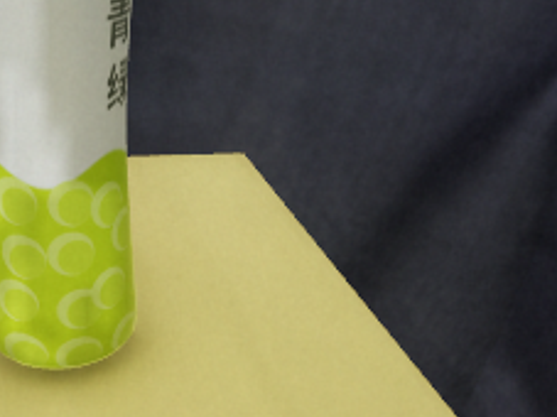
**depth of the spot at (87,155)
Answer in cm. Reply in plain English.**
Its depth is about 26.7 cm.

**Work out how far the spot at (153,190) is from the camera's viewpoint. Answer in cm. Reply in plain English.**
It's 47.7 cm away.

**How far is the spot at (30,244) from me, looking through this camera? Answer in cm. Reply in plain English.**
Its depth is about 27.3 cm.

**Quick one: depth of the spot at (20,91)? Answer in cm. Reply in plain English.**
I'd estimate 24.9 cm.

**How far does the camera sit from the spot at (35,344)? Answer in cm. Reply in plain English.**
About 29.1 cm from the camera.

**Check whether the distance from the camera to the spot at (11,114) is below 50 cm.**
yes

